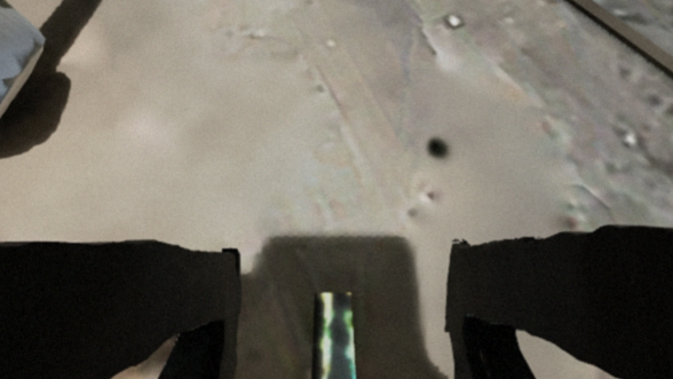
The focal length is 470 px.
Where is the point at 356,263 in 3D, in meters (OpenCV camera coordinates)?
(0.006, 0.021, 0.131)

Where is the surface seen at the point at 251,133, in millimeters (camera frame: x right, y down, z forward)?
(-28, -18, 153)

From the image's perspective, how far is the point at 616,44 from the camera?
6.95 inches

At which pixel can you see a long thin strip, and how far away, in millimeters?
[671,64], 168 millimeters

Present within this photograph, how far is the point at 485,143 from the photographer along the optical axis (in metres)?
0.153

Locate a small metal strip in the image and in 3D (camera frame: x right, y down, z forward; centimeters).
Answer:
(335, 332), at (0.0, 3.5, 11.7)

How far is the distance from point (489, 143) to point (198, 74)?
10.1cm

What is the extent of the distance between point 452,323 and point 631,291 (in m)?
0.045

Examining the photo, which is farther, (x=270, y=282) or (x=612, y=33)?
(x=612, y=33)

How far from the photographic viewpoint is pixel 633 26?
0.181m

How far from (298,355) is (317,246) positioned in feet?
0.098

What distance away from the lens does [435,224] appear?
13.8cm

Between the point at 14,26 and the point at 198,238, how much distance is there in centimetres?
8.0

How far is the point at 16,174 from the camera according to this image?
144mm

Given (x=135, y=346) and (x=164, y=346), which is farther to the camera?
(x=164, y=346)

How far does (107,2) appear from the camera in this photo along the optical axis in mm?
184

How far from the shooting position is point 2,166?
145 millimetres

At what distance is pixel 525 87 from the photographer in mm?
165

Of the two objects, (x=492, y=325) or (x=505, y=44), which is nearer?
(x=492, y=325)
